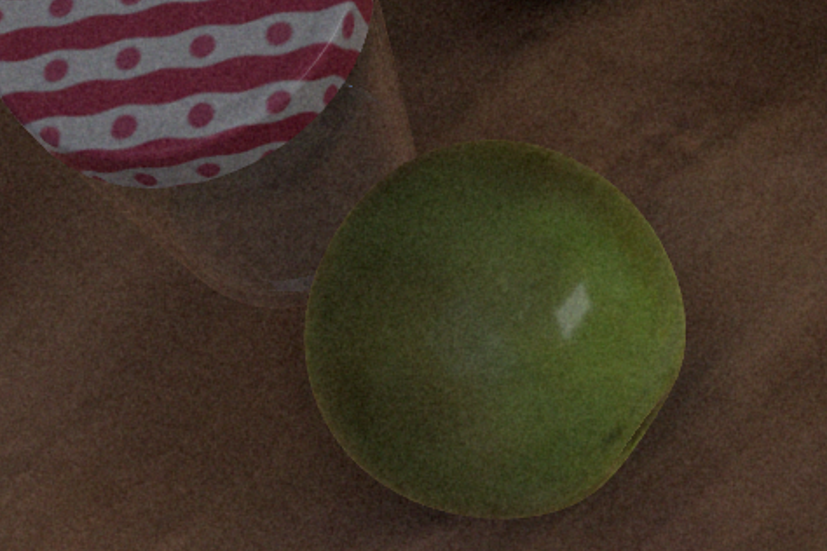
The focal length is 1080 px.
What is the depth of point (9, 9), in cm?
22.9
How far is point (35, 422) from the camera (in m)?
0.30
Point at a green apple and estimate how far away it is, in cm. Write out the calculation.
Pixel: (487, 253)
Opposite edges: (387, 486), (596, 172)
Size in pixels = √((596 - 387)² + (486 - 172)²) = 377 px
Actual size ≈ 7.5 cm
Depth = focal length × actual size / size in pixels = 1080 × 7.5 / 377 = 21.5 cm
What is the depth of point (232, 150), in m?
0.21
